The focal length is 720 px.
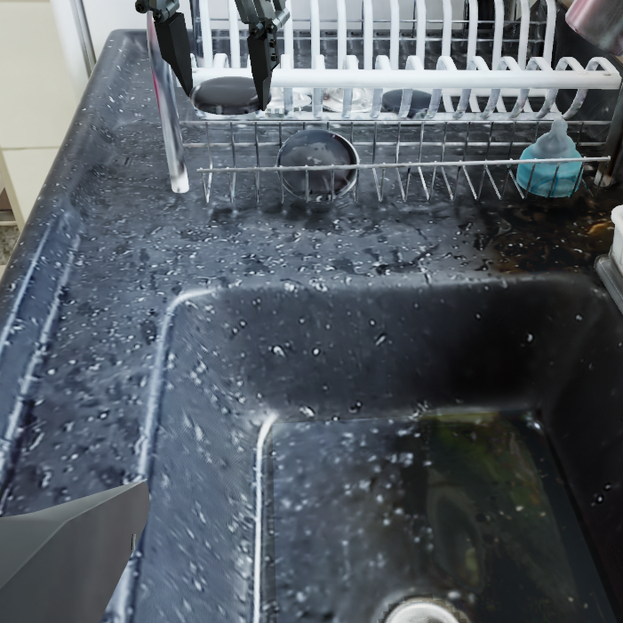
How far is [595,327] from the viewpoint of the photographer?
582 mm

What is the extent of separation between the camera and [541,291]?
23.67 inches

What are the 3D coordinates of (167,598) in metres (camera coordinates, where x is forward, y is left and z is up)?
(0.397, 0.079, -0.158)

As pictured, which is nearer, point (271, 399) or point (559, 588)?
point (559, 588)

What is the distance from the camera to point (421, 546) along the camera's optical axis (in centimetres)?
51.9

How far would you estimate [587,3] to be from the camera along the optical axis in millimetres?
226

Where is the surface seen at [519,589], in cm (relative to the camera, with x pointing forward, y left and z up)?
(48.8, -14.5, -19.5)

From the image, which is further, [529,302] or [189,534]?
[529,302]

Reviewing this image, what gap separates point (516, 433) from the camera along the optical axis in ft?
1.957

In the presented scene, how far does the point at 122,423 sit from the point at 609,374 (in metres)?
0.365

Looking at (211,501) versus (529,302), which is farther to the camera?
(529,302)

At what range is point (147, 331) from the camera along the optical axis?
0.537 metres

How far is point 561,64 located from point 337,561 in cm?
50.5

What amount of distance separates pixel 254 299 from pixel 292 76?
199 millimetres

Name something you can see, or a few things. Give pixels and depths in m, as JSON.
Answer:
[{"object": "small black disc", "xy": [236, 99], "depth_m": 0.546}]

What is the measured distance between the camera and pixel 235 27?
0.812 m

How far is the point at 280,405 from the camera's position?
2.004 ft

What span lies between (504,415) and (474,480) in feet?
0.256
